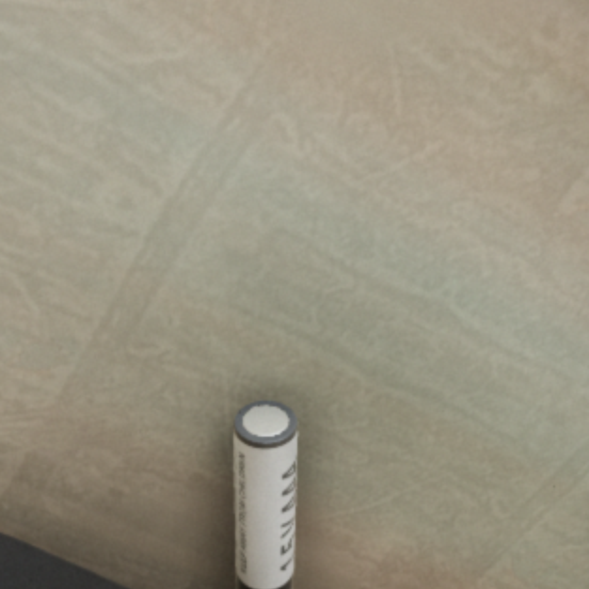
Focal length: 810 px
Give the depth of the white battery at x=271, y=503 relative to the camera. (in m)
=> Its depth is about 0.135 metres.
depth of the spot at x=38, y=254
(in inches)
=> Looks like 4.7 inches.
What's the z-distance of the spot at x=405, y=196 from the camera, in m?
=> Maybe 0.118 metres.
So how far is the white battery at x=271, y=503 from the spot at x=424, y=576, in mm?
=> About 44 millimetres, straight-line.
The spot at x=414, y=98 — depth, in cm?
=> Around 11.0 centimetres.
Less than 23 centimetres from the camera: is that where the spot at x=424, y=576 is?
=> Yes.
